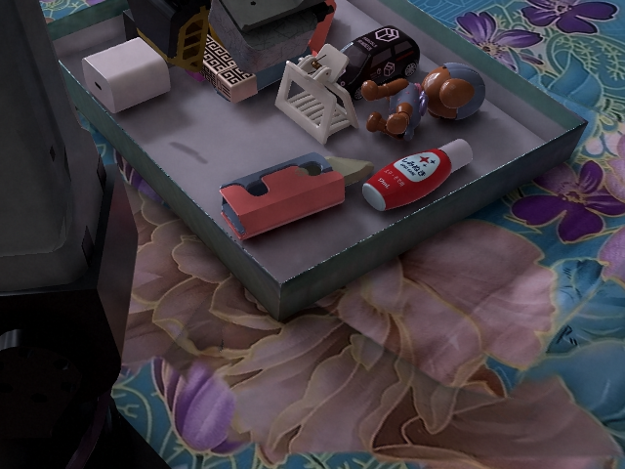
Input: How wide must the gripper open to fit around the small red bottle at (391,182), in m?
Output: about 0.03 metres
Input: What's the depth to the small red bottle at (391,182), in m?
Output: about 0.60 metres
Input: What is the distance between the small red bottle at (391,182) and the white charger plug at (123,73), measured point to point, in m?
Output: about 0.19 metres
